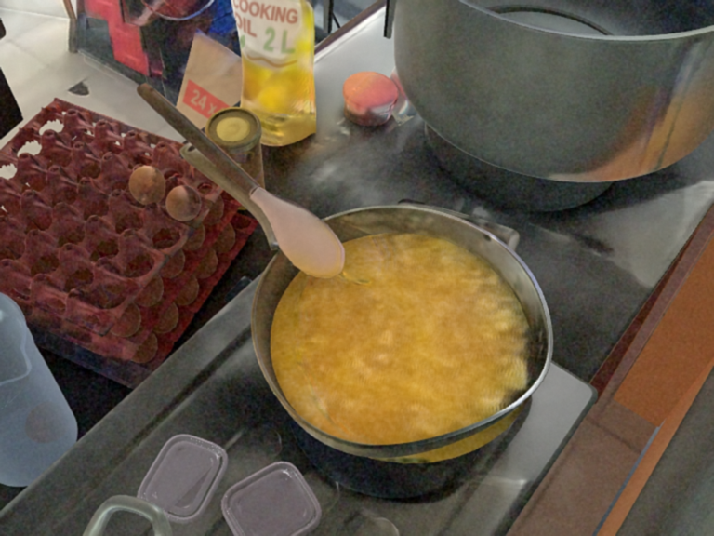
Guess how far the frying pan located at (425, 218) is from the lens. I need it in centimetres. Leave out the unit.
80.7
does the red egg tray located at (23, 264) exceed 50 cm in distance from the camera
yes
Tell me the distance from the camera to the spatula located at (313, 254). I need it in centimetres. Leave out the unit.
75.7
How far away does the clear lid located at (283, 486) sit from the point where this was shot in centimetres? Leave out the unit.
72.4
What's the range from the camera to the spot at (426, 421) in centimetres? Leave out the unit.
68.5
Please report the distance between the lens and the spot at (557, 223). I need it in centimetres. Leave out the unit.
107.4
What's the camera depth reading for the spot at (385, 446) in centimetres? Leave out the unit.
62.8
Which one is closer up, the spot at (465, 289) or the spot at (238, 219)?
spot at (465, 289)
